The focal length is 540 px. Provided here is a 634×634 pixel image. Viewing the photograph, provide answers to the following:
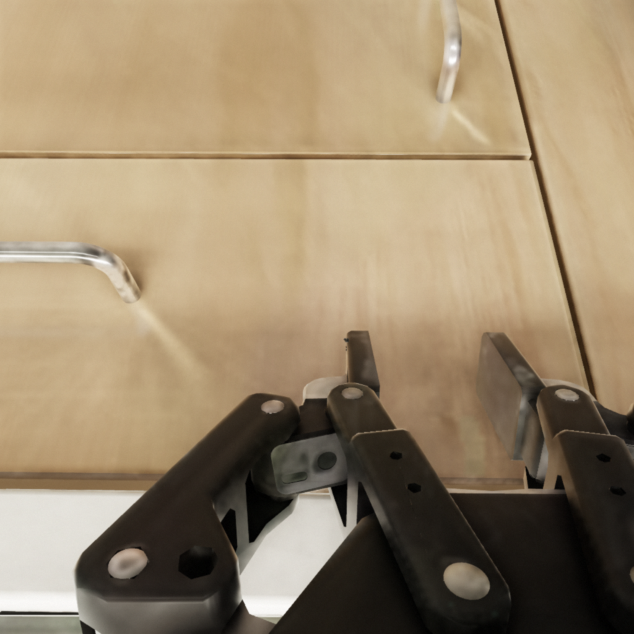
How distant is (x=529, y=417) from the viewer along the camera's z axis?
0.133 meters

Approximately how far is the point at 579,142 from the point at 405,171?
8.8cm

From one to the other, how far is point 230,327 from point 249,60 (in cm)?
16.3

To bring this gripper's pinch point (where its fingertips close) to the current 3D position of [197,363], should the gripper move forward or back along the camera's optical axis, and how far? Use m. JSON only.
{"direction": "forward", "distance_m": 0.033}

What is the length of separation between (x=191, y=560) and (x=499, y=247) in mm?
189

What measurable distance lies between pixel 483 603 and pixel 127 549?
5.1cm

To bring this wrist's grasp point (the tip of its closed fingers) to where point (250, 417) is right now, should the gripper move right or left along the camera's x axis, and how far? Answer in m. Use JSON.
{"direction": "left", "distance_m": 0.047}

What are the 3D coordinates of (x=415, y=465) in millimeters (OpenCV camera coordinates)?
(17, 26, 94)

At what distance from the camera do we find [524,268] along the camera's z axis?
0.225 meters

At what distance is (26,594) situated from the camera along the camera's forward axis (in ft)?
0.497

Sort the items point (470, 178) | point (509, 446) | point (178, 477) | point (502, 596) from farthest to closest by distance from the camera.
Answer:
point (470, 178) → point (509, 446) → point (178, 477) → point (502, 596)

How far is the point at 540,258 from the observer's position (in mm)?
228

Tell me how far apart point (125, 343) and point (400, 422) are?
10.8 cm

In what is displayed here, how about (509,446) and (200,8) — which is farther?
(200,8)

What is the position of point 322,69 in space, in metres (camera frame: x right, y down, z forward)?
(0.003, -0.132, 0.289)

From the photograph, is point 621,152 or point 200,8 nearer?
point 621,152

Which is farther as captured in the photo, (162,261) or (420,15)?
(420,15)

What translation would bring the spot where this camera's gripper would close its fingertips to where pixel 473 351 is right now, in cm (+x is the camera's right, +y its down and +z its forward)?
(2.6, 0.0, 3.4)

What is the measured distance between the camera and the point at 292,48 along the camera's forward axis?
29.8 cm

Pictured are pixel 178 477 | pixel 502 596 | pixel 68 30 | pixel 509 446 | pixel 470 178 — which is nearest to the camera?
pixel 502 596

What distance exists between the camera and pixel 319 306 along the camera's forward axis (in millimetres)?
218

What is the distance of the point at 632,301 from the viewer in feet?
0.722

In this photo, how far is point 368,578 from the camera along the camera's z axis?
8.1 cm

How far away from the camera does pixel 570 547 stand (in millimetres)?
86

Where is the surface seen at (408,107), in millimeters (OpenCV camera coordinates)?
(46, -106, 274)

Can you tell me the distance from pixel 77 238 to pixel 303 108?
0.127 metres

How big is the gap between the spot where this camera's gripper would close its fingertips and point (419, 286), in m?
0.056
